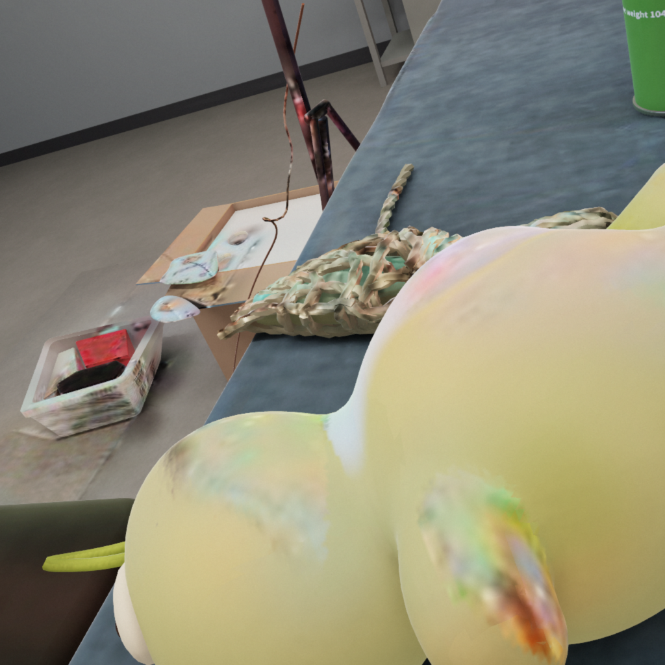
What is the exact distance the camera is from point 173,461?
0.701ft

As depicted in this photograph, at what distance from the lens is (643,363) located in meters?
0.162

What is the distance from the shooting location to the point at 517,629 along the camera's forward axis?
0.477 ft

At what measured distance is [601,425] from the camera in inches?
6.45

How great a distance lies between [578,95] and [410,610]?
45.6 cm

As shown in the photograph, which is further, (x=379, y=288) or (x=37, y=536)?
(x=37, y=536)

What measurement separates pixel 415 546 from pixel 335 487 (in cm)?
3.3

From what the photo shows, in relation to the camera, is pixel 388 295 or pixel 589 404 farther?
pixel 388 295

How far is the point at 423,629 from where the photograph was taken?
0.506 ft

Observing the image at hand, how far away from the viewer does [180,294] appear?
5.673 feet

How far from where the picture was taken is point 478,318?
177 millimetres

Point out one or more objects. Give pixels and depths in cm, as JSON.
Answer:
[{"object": "light stand", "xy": [316, 119], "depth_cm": 89.0}]

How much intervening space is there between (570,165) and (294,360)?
0.205 meters

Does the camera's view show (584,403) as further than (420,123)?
No

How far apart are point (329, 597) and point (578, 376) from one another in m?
0.078

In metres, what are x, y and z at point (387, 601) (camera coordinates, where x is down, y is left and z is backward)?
(0.065, -0.013, -0.186)

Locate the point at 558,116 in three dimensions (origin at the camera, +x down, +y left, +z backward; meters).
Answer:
(-0.144, -0.150, -0.511)

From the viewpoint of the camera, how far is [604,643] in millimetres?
212
